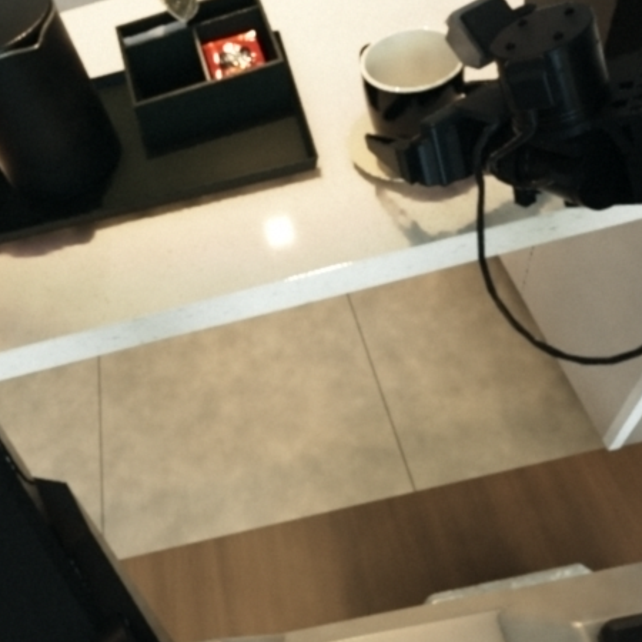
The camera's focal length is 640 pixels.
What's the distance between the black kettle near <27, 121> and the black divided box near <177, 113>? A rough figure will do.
16cm.
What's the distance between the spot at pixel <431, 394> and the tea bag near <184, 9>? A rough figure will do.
94cm.
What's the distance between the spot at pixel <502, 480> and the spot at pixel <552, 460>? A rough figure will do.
10cm.
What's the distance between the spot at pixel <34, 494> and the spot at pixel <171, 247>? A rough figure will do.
30cm.
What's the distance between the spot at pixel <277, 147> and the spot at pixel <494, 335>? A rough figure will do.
89cm.
